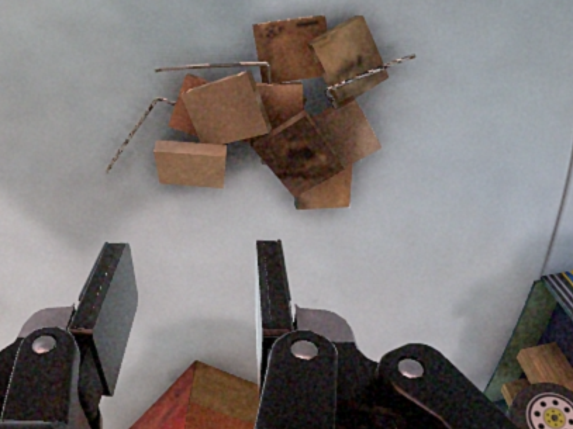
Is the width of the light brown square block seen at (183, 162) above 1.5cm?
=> yes
